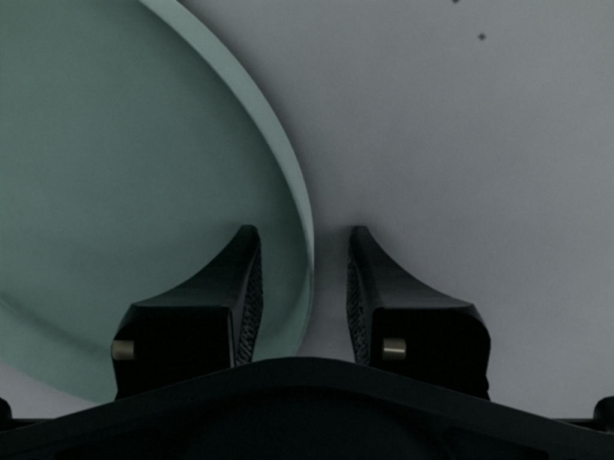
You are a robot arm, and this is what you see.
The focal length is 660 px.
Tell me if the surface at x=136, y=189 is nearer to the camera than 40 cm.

Yep

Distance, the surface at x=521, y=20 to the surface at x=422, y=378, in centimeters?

8.5 cm

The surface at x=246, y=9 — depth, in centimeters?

Estimated at 17.3 cm.

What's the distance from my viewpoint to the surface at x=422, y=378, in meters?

0.142 m or so.

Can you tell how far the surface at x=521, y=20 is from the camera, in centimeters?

That's 15.3 cm.

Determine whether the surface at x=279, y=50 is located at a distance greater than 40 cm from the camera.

Nope

